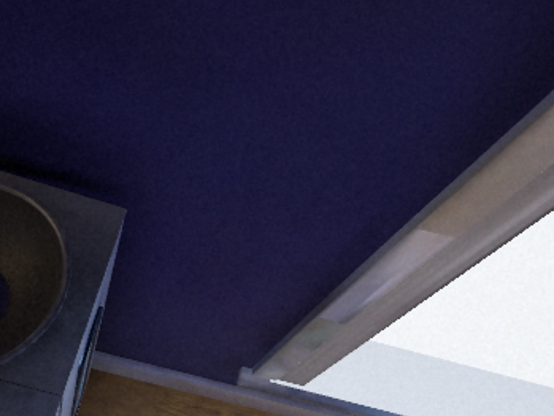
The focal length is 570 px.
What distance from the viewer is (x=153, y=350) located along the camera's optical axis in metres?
1.166

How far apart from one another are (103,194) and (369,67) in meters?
0.382

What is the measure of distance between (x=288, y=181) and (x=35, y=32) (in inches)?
12.14

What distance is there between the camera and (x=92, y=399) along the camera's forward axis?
1.251 m

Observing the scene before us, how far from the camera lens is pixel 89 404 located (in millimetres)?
1244

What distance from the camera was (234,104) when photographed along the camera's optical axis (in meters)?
0.549

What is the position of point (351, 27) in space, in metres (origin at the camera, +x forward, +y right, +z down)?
(0.464, 0.060, -0.148)

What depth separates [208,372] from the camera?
1236 millimetres

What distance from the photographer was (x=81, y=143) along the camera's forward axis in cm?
62.4

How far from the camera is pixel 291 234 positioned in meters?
0.737

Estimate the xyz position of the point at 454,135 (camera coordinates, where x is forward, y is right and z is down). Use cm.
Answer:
(55.9, 16.8, -7.1)

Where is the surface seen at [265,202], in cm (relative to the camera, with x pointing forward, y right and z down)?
(68.4, -1.5, -0.8)

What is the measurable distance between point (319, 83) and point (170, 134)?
175 mm

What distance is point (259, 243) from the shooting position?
76.6cm

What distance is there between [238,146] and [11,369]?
12.46 inches

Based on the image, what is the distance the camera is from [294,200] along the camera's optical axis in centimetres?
67.5
